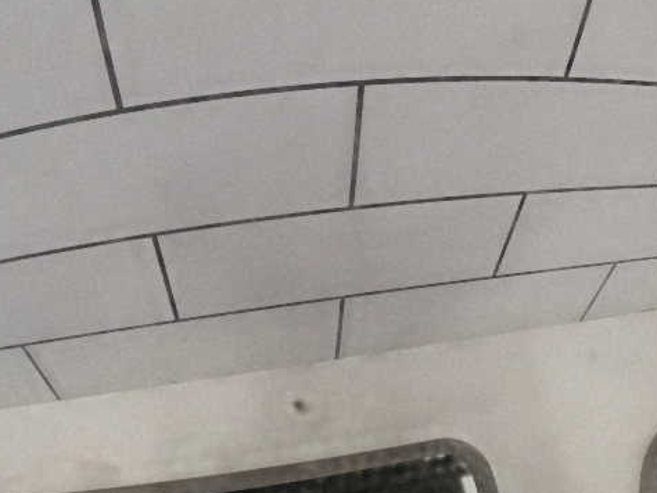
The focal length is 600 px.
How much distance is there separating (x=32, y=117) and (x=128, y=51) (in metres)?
0.03

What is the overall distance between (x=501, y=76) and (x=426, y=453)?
0.12 meters

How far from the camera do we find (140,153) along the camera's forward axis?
125 millimetres

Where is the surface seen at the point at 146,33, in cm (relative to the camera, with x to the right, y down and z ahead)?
(-3.3, -4.1, 10.5)

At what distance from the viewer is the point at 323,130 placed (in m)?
0.13

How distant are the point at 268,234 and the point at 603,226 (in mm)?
106

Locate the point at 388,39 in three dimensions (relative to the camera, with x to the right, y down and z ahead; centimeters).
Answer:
(1.2, -4.2, 11.7)

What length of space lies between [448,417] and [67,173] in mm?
140

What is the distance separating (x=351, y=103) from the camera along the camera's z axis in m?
0.13

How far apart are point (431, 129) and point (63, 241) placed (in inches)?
3.62

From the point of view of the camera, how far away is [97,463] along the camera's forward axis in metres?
0.18

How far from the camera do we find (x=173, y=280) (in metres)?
0.16

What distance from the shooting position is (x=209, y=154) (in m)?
0.13

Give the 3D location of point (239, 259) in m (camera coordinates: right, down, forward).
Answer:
(-0.023, 0.003, 0.157)

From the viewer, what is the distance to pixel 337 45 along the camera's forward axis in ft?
0.38

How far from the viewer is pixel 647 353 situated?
21.3 cm

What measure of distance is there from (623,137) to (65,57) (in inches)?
5.37

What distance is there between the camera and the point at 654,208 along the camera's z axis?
0.18 meters
